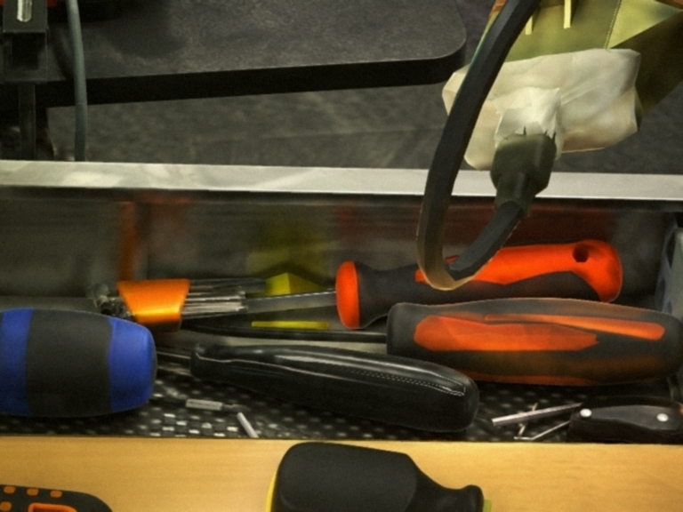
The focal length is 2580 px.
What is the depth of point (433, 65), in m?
1.147
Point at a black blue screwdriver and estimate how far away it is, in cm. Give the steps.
Pixel: (72, 376)
Endpoints: (78, 311), (78, 416)
Apparent size = 416 - 311 = 105 px
True size: about 3.9 cm
Distance from the camera = focal length * true size / apparent size = 2580 * 3.9 / 105 = 95.8 cm
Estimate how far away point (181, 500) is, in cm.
74.8
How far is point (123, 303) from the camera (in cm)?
96.5
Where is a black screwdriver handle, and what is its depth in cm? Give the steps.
Pixel: (445, 396)
Endpoints: (193, 349), (478, 406)
Apparent size = sqrt((478 - 193)^2 + (406 - 349)^2) = 291 px
True size: about 10.8 cm
Distance from the camera = focal length * true size / apparent size = 2580 * 10.8 / 291 = 95.8 cm
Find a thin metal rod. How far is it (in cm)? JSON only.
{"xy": [492, 421], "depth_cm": 95.4}
